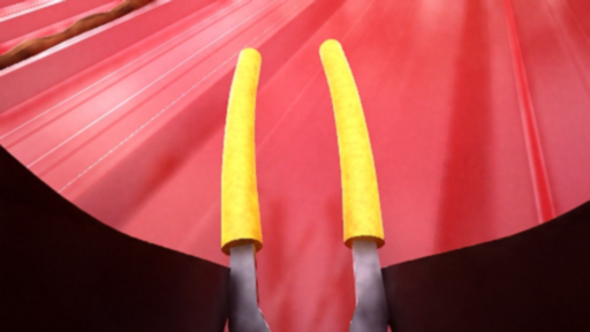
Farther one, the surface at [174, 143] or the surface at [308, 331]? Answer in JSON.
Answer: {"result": "surface at [174, 143]"}
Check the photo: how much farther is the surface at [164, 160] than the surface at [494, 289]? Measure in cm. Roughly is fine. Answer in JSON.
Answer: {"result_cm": 18}
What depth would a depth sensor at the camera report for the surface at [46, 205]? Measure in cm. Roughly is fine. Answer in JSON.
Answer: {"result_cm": 3}
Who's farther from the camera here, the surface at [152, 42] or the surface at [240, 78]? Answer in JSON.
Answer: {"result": "surface at [152, 42]"}
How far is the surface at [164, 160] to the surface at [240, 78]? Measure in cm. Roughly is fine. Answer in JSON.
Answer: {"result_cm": 11}
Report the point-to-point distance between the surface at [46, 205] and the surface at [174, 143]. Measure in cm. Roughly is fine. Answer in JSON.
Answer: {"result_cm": 22}
